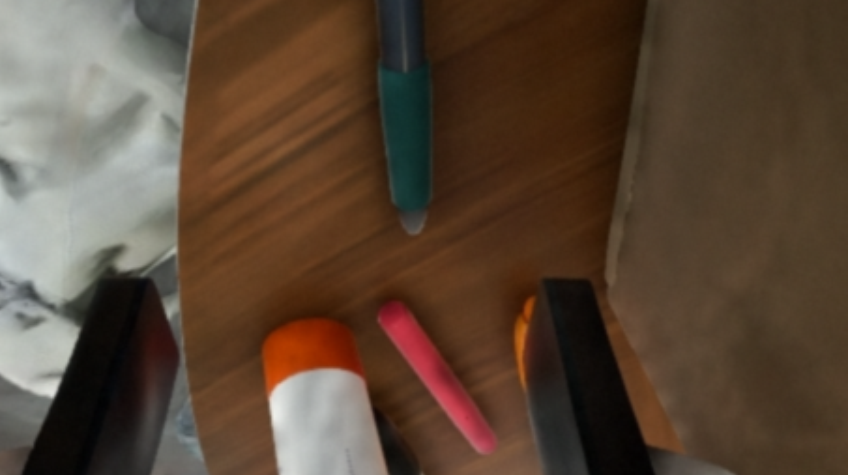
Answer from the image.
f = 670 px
how far is the pink marker located at (453, 395) away from the gripper tips
a: 46 mm
b: 77 mm
c: 127 mm

c: 127 mm

How far should the hand move laterally to line up with pixel (446, 371)?
a: 27 mm right
b: 27 mm left

a: 27 mm right

How far in the gripper's pointing direction does pixel (431, 462) lie beyond the fingertips?
a: 121 mm
b: 252 mm
c: 58 mm

c: 58 mm

Would a 94 mm advance of the TCP along its approach vector fall short of pixel (446, 371)?
a: Yes
b: No

b: No

Determine if the end effector, advanced 33 mm along its pointing direction, would still be short of pixel (251, 8).
a: Yes
b: No

a: Yes

how much to nudge the hand left or right for pixel (431, 462)
a: 27 mm left
b: 27 mm right

b: 27 mm right

So if I just push forward from here, do I pass within 50 mm of pixel (251, 8)?
a: Yes
b: No

a: Yes

